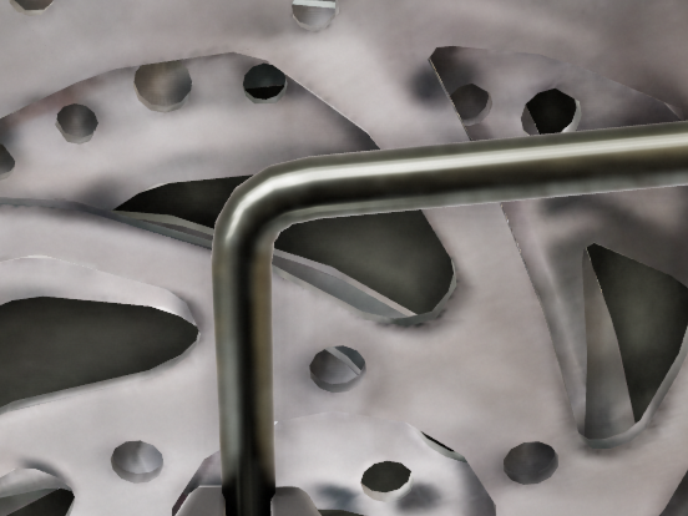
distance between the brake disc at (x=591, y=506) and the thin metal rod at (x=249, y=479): 4.4 centimetres
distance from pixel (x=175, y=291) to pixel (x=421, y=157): 3.4 centimetres
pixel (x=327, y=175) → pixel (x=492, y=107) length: 2.4 centimetres
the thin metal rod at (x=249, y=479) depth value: 10.4 centimetres
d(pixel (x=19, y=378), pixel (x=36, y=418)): 1.0 centimetres
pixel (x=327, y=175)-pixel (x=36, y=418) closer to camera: Pixel (x=327, y=175)
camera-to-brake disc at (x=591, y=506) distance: 12.9 centimetres
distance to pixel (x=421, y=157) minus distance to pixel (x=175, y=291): -2.3 centimetres
